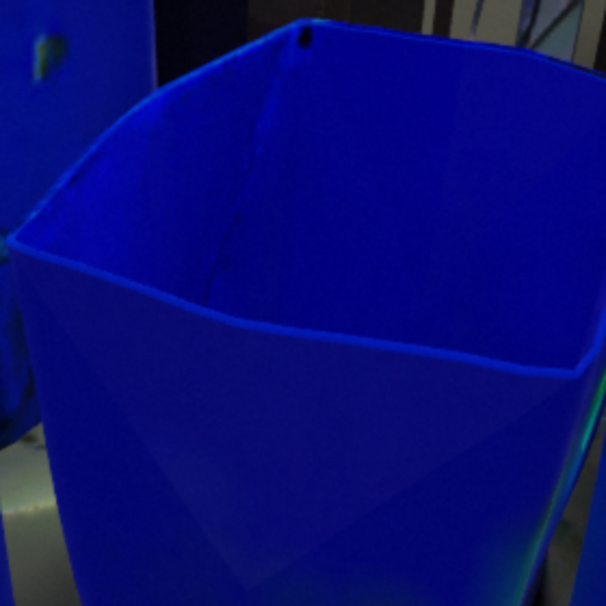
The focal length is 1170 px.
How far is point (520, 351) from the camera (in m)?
1.727
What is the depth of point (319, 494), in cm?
118.9
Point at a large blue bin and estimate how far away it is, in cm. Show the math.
Position in the image: (334, 524)
Opposite edges: (17, 294), (584, 464)
Size in pixels = √((584 - 17)² + (464 - 294)²) = 592 px
Real size ≈ 61.2 cm
Distance = focal length · real size / size in pixels = 1170 · 61.2 / 592 = 121.0 cm
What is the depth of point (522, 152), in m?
1.595
